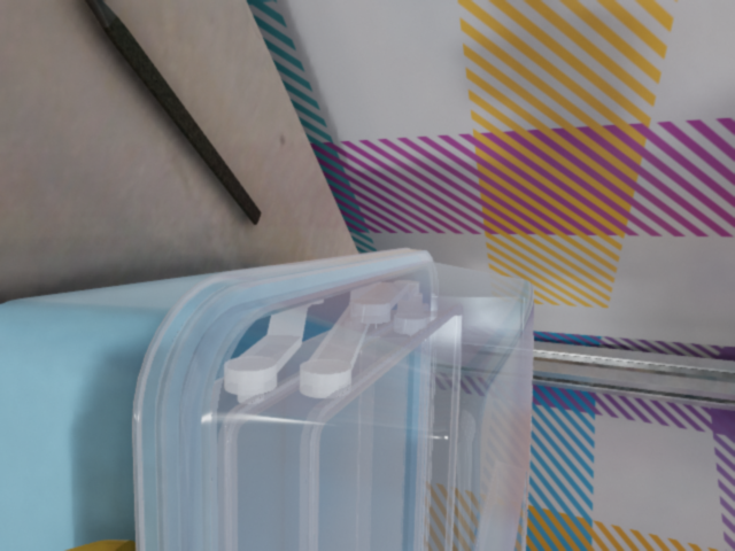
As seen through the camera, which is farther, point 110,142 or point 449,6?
point 449,6

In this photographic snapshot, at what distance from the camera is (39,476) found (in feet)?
0.32

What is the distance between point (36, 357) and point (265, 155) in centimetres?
14.1

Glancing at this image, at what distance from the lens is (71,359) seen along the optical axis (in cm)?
9.2

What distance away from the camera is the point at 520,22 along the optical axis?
0.22 meters

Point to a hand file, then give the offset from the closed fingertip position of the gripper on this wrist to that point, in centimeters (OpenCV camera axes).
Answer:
[203, 147], offset (-6.1, -9.9, 8.6)

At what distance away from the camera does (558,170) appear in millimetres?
279

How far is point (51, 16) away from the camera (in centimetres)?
12.4

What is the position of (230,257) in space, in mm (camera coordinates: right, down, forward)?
(-56, -7, 197)

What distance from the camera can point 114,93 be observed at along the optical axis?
0.14m

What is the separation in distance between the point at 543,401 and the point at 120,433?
0.42 m

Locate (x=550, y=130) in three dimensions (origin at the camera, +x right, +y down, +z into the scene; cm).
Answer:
(9.9, -7.8, 25.9)

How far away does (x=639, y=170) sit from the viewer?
0.27 meters

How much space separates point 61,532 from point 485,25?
0.24m

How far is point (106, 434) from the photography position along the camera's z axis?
0.288 feet

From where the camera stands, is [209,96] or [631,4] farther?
[631,4]

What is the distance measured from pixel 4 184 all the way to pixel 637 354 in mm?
432

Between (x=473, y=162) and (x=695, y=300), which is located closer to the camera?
(x=473, y=162)
